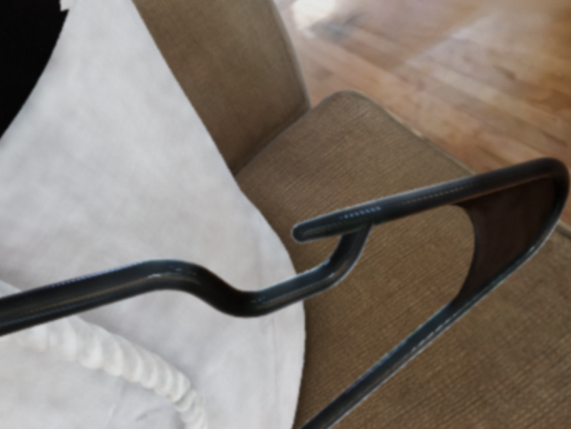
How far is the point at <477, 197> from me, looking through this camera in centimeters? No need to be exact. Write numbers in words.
Eleven centimetres
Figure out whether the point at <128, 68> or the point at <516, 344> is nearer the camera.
The point at <128, 68>
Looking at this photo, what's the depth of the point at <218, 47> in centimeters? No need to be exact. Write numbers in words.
Forty-four centimetres
